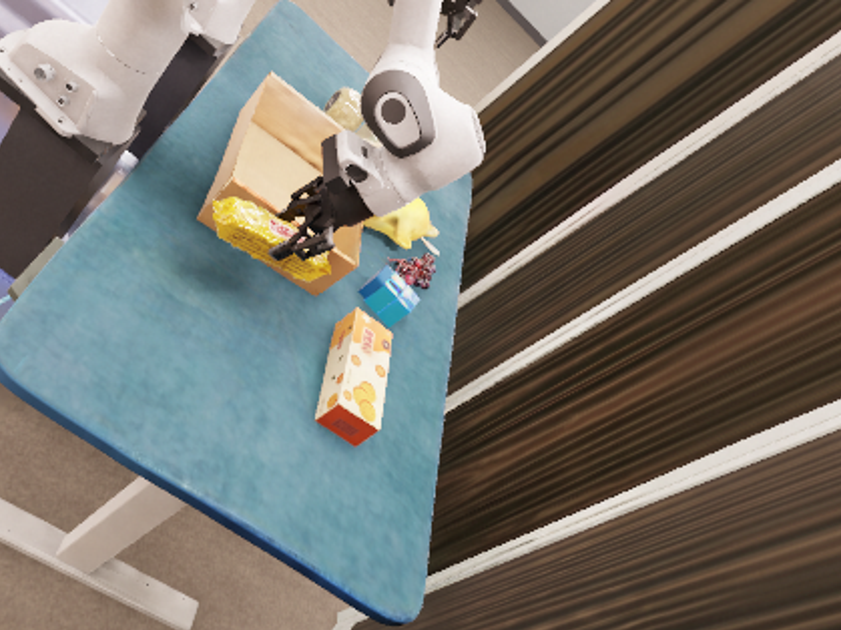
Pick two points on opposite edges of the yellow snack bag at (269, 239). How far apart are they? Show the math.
True size ≈ 6.6 cm
Edge pixels: (259, 258), (281, 220)
Size in pixels = √((281 - 259)² + (258 - 220)²) = 44 px
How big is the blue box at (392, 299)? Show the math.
True size ≈ 9.6 cm
Edge pixels: (371, 278), (407, 314)
Size in pixels = √((407 - 371)² + (314 - 278)²) = 51 px
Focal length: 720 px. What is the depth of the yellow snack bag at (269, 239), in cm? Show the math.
Distance = focal length × true size / size in pixels = 720 × 6.6 / 44 = 108.0 cm
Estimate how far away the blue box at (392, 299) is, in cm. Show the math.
Distance = focal length × true size / size in pixels = 720 × 9.6 / 51 = 135.5 cm
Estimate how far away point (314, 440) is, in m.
1.11
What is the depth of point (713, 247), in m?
1.53
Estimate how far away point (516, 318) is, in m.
2.02
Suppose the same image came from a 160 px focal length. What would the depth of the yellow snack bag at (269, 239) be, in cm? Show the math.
Distance = focal length × true size / size in pixels = 160 × 6.6 / 44 = 24.0 cm
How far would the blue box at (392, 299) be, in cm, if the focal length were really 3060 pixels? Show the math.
Distance = focal length × true size / size in pixels = 3060 × 9.6 / 51 = 576.0 cm
